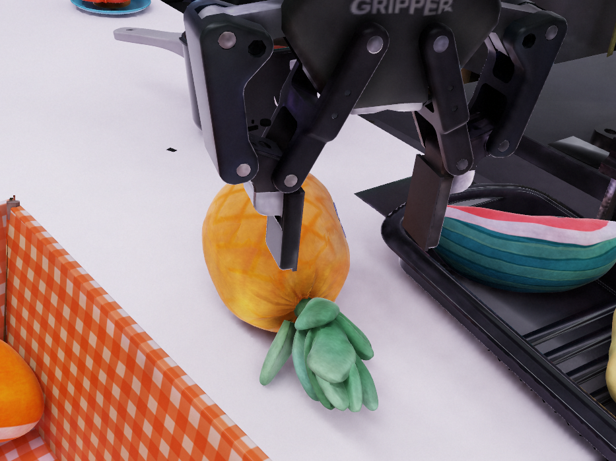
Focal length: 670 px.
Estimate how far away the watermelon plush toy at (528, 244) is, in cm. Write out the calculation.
Actual size ~ 5.1 cm
Opposite edges: (524, 292), (531, 215)
Size in pixels = sqrt((531 - 524)**2 + (292 - 215)**2) = 77 px
Distance = focal length * actual size / size in pixels = 670 * 5.1 / 77 = 44.4 cm
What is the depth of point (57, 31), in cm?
77.1
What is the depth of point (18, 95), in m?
0.615
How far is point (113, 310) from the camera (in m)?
0.242
